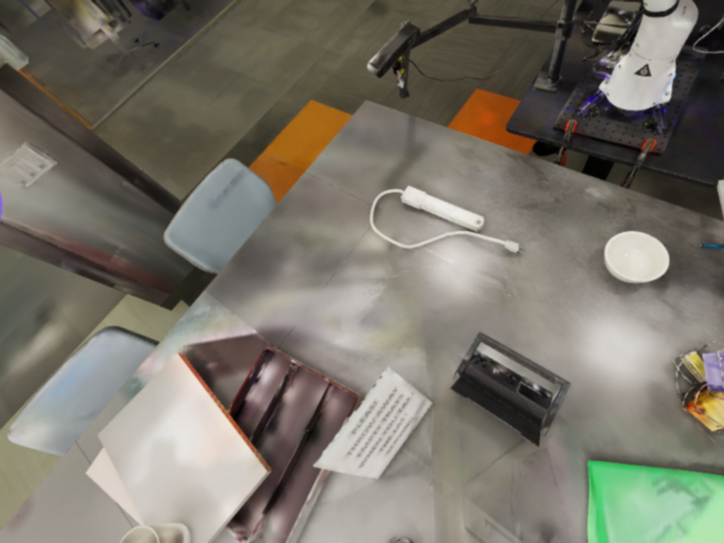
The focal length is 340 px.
How far is the white power strip @ (409, 195) to the surface at (286, 280)? Answer in mm. Leave out the unit.
Answer:
456
How distant is the box @ (166, 477) from the white paper sign @ (370, 436)? Answer in mm. Leave out the unit.
Answer:
523
Give me the depth of the white power strip @ (409, 195). Answer in mm. Leave out the unit.
Answer:
1026
Quick check: how far is the surface at (591, 94) from the surface at (270, 469)? Answer in mm. Leave out the unit.
Answer:
1402
Need to know if the box @ (166, 477) is further from the camera than the white paper sign @ (370, 436). (Y/N)
Answer:
Y.
Find the real distance, not the image one, between the surface at (646, 20) and the surface at (443, 369). Answer in mm. Leave out the unit.
Answer:
975
